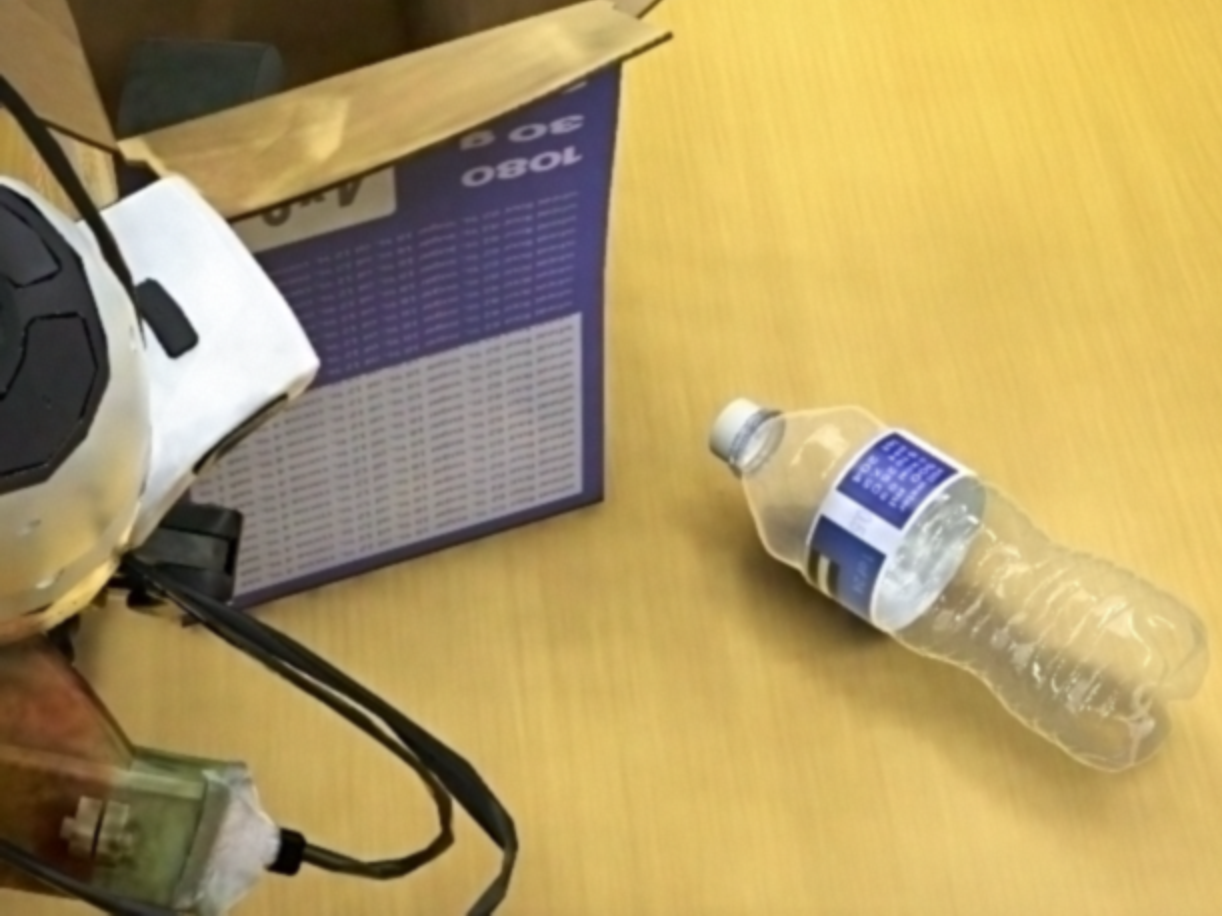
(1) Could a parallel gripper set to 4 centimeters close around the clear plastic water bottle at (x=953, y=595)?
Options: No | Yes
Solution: No
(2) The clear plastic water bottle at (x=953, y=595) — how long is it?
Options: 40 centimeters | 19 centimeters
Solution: 19 centimeters
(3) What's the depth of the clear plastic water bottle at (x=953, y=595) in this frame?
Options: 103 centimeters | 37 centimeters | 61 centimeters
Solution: 103 centimeters
